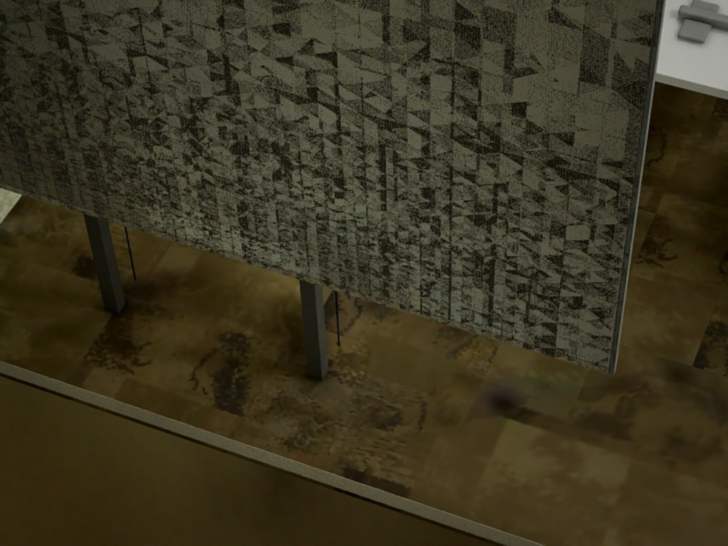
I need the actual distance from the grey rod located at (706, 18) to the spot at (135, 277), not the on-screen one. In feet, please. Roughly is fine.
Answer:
6 feet
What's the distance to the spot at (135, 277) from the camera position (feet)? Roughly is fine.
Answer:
15 feet
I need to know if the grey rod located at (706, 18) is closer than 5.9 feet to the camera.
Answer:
no
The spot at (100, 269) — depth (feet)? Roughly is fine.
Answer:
15 feet
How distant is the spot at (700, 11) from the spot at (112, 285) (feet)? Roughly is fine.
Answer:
6 feet
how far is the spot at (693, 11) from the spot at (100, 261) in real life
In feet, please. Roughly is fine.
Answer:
6 feet
